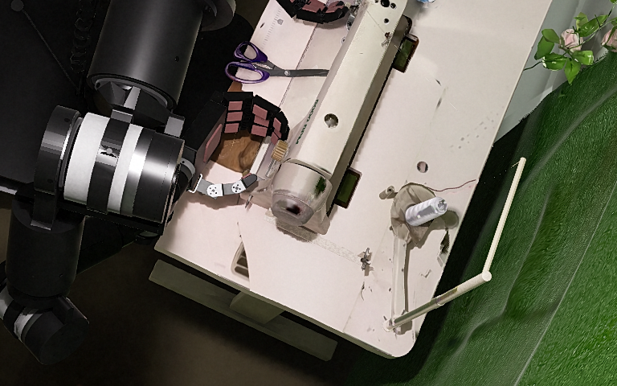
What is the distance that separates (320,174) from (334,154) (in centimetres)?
4.5

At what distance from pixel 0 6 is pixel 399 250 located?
1075 mm

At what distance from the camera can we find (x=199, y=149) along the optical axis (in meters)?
2.374

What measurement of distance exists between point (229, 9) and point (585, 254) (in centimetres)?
72.7

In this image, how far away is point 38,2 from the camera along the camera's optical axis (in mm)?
2956

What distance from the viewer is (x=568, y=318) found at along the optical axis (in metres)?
2.043

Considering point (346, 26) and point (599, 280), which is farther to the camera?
point (346, 26)

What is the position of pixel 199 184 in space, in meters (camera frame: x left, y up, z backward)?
(0.205, 0.016, -2.468)

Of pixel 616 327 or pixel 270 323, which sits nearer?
pixel 616 327

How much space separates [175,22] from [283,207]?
25.90 inches

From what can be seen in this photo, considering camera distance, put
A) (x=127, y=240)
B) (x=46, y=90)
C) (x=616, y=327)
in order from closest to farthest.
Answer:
(x=616, y=327) → (x=127, y=240) → (x=46, y=90)

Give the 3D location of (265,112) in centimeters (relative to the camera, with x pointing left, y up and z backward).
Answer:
(8.1, 15.0, -246.4)

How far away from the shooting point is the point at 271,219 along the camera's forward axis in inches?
102.72

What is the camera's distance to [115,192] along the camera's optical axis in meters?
1.778

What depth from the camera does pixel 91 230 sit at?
2.153 metres

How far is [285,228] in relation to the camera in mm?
2611

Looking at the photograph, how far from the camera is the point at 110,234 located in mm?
2166

